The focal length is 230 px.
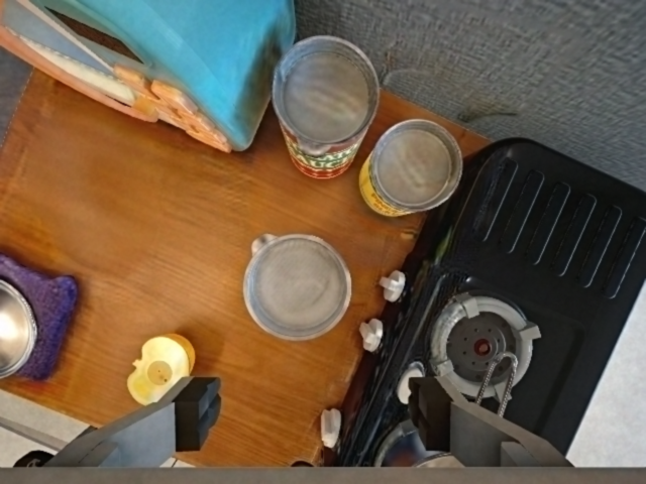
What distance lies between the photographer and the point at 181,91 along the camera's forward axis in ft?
0.40

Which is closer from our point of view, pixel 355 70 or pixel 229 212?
pixel 355 70

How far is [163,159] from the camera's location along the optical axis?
0.724ft

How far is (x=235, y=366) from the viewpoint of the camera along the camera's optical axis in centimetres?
22.8

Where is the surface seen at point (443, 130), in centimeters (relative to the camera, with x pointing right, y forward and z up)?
(8.7, 17.0, 8.1)

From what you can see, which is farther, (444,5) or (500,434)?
(444,5)

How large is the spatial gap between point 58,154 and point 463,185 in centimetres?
36.3

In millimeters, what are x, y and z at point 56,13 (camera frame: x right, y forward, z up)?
(-102, 89, 87)

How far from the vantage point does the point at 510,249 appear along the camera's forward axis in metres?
0.19

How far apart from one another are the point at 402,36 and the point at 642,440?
5.881ft

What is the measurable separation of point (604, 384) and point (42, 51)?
1.75m

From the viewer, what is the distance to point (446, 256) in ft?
0.61

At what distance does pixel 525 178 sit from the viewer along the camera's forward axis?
186 millimetres

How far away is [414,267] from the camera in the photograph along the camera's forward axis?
0.20 m

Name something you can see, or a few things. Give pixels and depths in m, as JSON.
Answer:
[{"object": "tomato sauce can", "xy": [309, 86], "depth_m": 0.147}, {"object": "purple cloth", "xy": [54, 294], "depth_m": 0.210}, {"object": "yellow can", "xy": [387, 177], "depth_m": 0.178}, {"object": "stove knob", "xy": [372, 338], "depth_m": 0.199}]

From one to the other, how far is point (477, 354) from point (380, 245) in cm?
11.7

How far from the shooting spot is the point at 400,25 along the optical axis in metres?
0.17

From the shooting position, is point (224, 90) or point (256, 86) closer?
point (224, 90)
